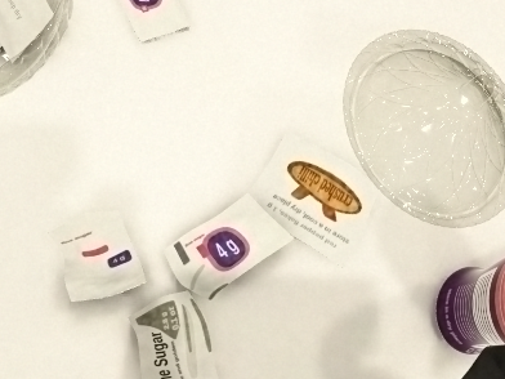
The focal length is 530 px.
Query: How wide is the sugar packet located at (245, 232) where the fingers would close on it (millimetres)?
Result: 30 mm
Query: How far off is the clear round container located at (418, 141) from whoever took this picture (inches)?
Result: 10.1 in
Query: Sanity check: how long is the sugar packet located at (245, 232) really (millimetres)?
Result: 55 mm
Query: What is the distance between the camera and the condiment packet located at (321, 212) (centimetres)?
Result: 26.8 cm
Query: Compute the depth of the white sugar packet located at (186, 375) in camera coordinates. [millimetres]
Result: 242 mm
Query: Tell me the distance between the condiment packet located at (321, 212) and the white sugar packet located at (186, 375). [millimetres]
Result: 108 mm
